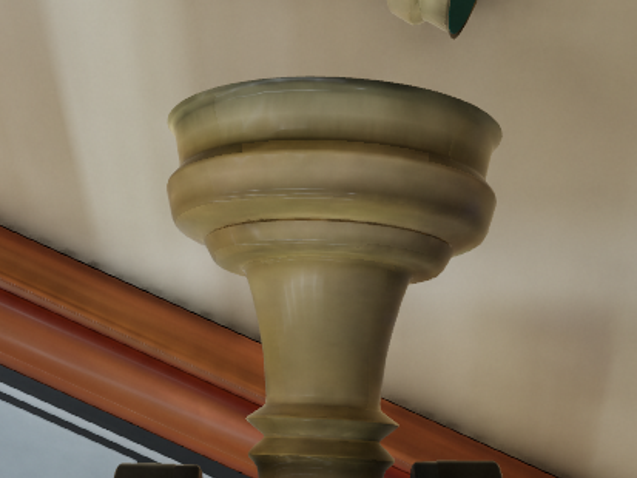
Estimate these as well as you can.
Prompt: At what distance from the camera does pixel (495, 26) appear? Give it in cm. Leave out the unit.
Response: 17.3

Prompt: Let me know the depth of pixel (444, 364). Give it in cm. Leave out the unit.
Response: 22.1

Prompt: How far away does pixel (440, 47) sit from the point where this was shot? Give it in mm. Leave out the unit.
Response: 178

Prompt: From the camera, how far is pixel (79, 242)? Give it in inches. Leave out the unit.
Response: 8.9

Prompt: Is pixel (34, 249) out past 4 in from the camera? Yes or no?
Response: yes

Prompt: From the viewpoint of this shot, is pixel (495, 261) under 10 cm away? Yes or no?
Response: no

